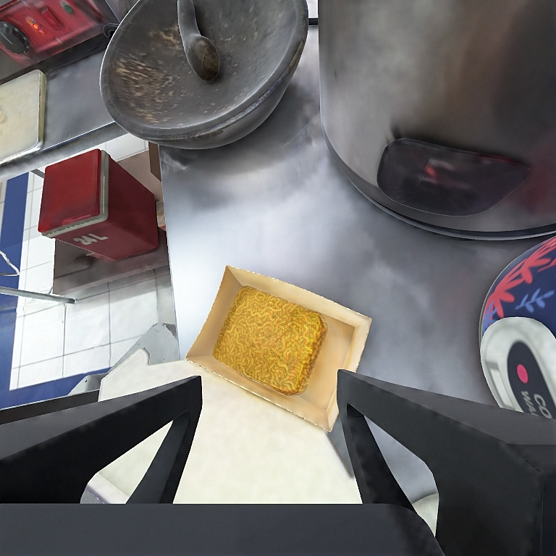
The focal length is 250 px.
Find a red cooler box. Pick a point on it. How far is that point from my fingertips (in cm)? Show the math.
Where the fingertips would meet: pixel (269, 388), depth ≈ 10.4 cm
Red cooler box: pixel (112, 207), depth ≈ 100.2 cm
Ahead = object depth − fingertip depth = 100.2 − 10.4 = 89.8 cm
Right of the fingertips ≈ -65.7 cm
Down from the fingertips ≈ -32.7 cm
Distance = √(ahead² + right² + down²) = √(89.8² + (-65.7)² + (-32.7)²) = 116.0 cm
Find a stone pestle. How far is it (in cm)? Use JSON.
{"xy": [190, 34], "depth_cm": 40.1}
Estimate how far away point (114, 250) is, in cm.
119.3
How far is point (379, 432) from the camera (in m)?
0.287
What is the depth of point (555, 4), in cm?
11.5
